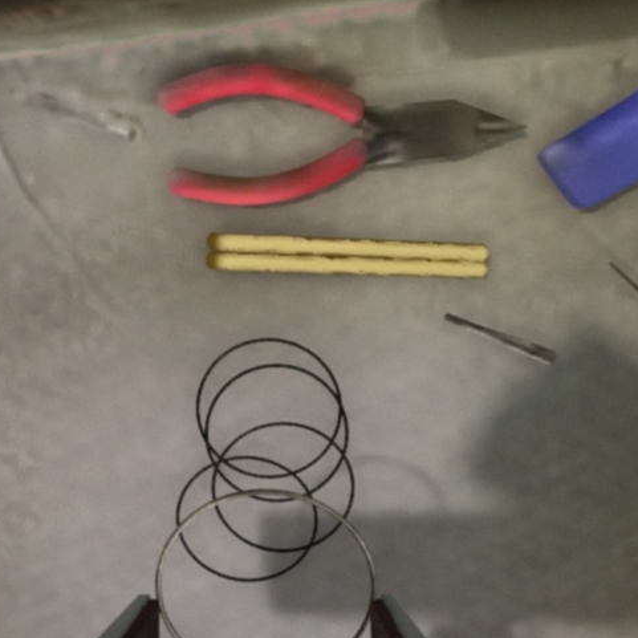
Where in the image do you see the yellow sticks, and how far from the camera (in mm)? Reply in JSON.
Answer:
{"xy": [434, 252], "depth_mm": 261}

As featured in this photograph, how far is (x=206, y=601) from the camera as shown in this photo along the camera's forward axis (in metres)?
0.284

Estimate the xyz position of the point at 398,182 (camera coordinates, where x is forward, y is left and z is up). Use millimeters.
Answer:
(265, -31, 53)

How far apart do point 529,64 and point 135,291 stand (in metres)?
0.176

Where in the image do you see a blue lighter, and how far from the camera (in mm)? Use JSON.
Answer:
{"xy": [594, 167], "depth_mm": 256}

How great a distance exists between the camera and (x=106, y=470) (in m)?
0.274

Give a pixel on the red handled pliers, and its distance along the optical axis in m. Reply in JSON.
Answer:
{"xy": [422, 124], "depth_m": 0.254}

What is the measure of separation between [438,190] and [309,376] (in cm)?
9.0

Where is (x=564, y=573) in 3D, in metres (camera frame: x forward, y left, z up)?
(0.289, -0.107, -0.111)

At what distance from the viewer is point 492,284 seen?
272 millimetres

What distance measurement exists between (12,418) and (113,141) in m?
0.122

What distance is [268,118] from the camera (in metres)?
0.259

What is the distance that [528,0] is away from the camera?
0.848 feet

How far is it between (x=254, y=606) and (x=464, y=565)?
94 mm

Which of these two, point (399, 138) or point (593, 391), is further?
point (593, 391)

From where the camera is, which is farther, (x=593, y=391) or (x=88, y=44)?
(x=593, y=391)

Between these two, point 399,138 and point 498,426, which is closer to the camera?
point 399,138

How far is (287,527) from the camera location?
281mm

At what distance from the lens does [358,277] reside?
0.269 metres

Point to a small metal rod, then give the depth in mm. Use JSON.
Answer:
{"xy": [537, 349], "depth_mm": 270}

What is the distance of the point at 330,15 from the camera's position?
0.255m
